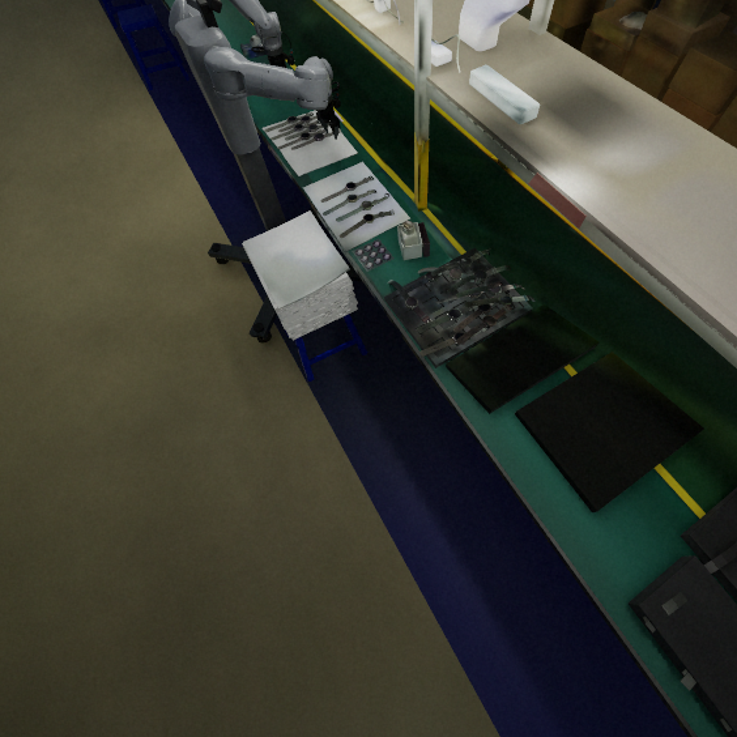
What's the spatial distance between the long white block seen at <515, 105> and the black tray seen at <523, 348>? A rough figure will do. Reply in plain English.
Estimated: 0.7 m.

Checking: how far is the spot at pixel <549, 318> from the spot at pixel <316, 245>? A rough figure will do. Reply in plain English.
About 1.0 m apart.

Which is more close to camera, the long white block seen at <515, 105> or the black tray seen at <523, 348>? Reply in plain English.
The long white block, it seems.

